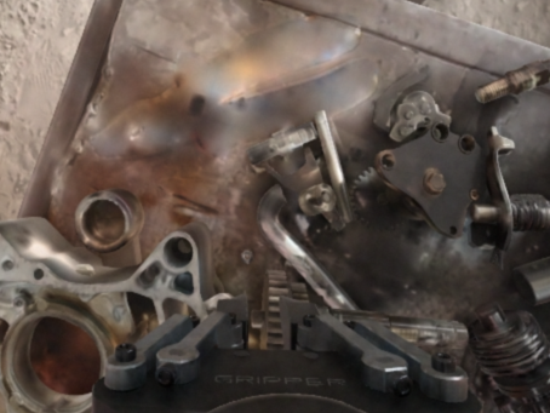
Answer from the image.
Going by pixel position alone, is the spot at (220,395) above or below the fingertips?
The spot at (220,395) appears below the fingertips in the frame.
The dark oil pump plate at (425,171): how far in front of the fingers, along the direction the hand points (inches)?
2.2 inches more.
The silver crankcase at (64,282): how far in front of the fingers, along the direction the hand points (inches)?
1.3 inches more.
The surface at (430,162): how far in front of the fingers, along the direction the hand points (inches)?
2.3 inches more.
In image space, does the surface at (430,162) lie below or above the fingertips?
The surface at (430,162) appears above the fingertips in the image.
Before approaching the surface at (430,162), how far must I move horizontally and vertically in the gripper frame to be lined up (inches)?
Shift 4.2 inches right and 2.7 inches up.
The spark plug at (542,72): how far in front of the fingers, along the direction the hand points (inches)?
2.4 inches more.
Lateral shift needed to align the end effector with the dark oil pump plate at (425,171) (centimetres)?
Best guess: 10.2 centimetres right.
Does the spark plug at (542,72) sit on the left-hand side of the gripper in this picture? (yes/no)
No.
